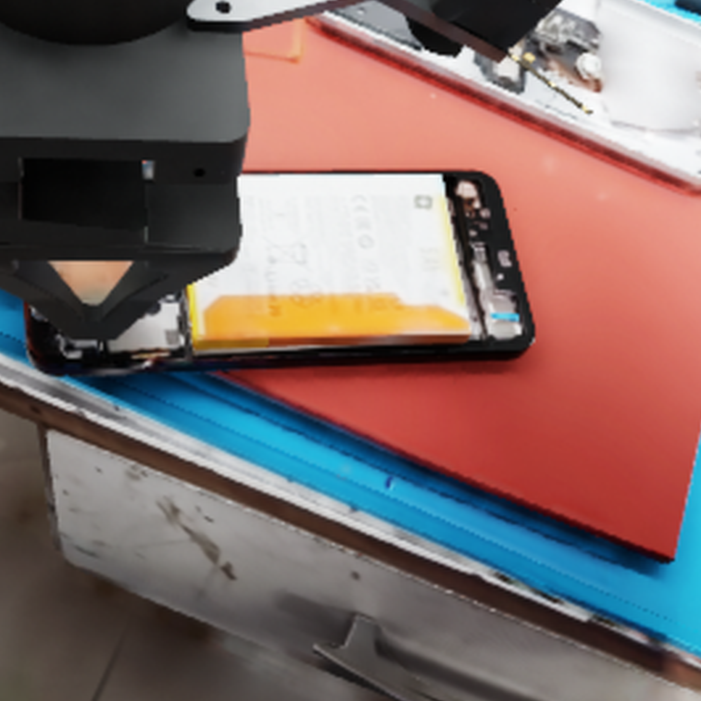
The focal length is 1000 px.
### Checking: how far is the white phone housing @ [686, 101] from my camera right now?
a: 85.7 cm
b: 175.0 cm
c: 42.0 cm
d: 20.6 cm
c

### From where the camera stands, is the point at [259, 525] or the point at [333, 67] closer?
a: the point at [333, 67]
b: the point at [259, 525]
b

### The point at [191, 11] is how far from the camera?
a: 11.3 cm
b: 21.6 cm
b

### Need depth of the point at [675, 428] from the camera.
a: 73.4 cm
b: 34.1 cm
b

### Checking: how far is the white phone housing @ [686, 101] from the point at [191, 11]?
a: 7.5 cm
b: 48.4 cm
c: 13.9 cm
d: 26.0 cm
d

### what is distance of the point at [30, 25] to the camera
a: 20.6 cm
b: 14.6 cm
a

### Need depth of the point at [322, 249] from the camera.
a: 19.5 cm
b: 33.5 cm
b

